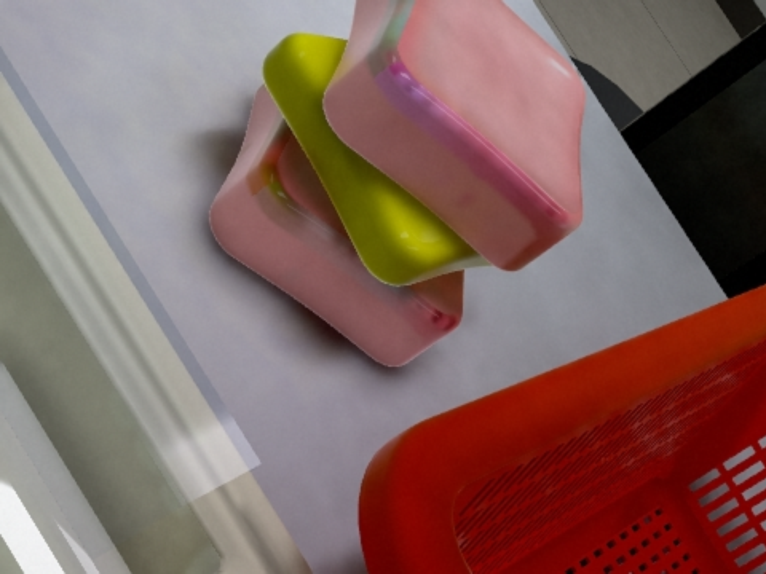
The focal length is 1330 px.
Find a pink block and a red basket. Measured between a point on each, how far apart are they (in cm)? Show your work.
Pink block: at (463, 88), depth: about 41.6 cm
Red basket: at (642, 440), depth: about 44.5 cm
Gap in the image plane: about 12.8 cm
Depth gap = 44.5 - 41.6 = 2.9 cm
Total distance = sqrt(gap in the image plane^2 + depth gap^2) = sqrt(12.8^2 + 2.9^2) = 13.1 cm
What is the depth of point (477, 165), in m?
0.412
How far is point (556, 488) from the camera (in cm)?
39.0
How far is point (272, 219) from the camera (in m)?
0.424
